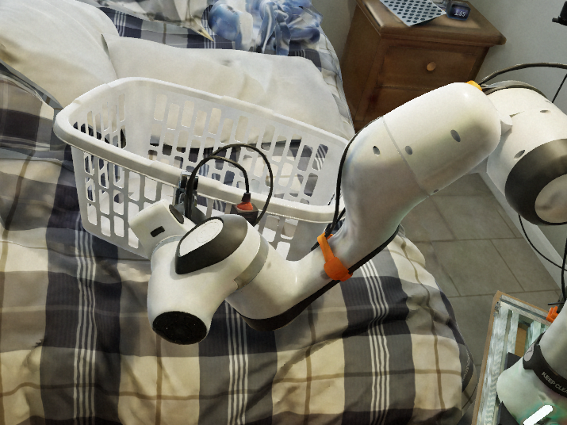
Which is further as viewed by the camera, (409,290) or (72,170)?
(72,170)

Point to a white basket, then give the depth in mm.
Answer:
(152, 174), 1023 mm

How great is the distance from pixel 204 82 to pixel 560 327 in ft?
3.662

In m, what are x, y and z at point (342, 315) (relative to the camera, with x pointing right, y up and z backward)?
(0.124, -0.218, -1.239)

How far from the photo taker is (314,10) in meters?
2.396

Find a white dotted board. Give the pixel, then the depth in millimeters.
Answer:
[408,21], 2682 millimeters

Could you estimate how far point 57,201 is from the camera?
131.7 cm

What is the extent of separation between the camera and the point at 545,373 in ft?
3.188

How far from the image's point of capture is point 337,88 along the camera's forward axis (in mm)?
2075

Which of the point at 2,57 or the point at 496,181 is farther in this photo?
the point at 2,57

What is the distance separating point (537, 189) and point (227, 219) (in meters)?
0.365

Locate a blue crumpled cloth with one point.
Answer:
(247,17)

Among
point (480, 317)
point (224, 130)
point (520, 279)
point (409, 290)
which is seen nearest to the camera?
point (409, 290)

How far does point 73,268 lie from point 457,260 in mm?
1759

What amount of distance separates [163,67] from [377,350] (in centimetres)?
95.4

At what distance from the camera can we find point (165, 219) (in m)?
0.815

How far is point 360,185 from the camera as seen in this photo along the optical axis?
2.190ft

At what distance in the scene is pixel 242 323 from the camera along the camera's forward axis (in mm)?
1185

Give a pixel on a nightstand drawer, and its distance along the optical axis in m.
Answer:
[392,62], 2.778 m

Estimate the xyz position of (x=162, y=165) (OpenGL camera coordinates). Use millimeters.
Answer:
(-210, 82, -1019)

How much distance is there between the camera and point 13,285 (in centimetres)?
110.3
